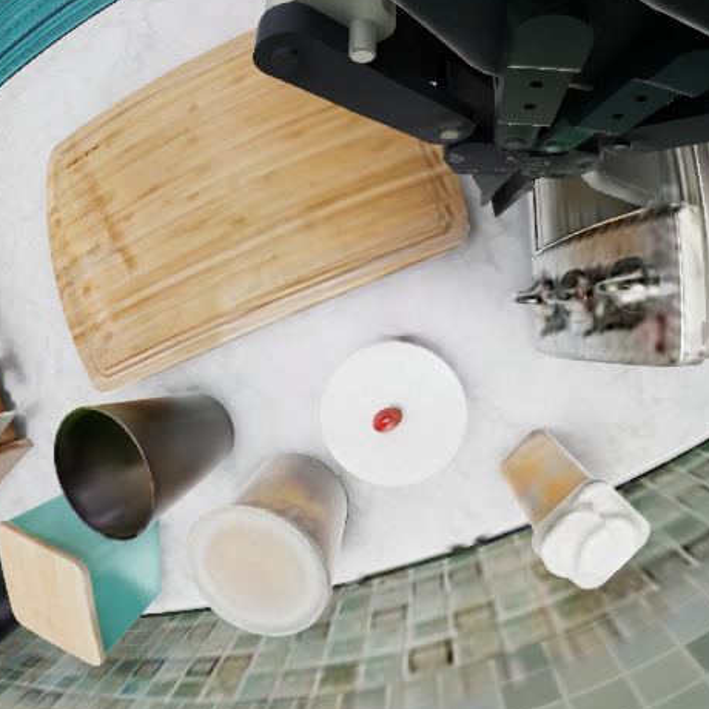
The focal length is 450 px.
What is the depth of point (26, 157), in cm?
40.6
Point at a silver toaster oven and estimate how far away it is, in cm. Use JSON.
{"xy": [611, 242], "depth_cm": 23.6}
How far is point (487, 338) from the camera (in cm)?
39.4
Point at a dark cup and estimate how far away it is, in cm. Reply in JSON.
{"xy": [110, 466], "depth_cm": 29.5}
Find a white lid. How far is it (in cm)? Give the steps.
Position in the image: (404, 403)
Edge pixels: (342, 362), (445, 465)
Size in pixels = sqrt((445 - 342)**2 + (465 - 362)**2) = 146 px
Real size ~ 11.1 cm
Distance = focal length * real size / size in pixels = 450 * 11.1 / 146 = 34.2 cm
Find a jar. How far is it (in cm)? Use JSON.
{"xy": [285, 487], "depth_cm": 31.1}
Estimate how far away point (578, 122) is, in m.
0.087
